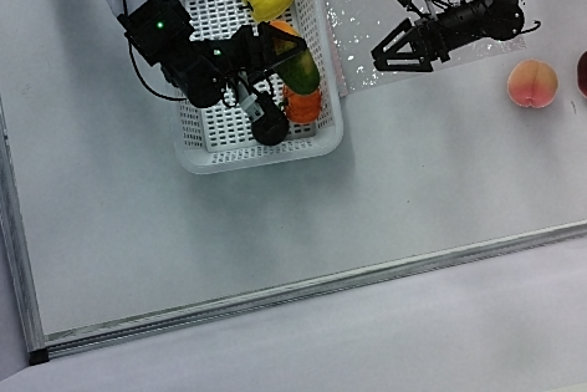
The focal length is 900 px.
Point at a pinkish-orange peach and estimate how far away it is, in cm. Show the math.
Pixel: (537, 76)
Opposite edges: (507, 83), (558, 83)
Size in the image = 558 - 507 = 51 px
True size ≈ 7.8 cm
Depth = focal length * true size / size in the image = 900 * 7.8 / 51 = 137.6 cm
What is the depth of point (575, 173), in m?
1.487
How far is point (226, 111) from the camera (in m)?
1.515
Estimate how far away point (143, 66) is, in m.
1.534
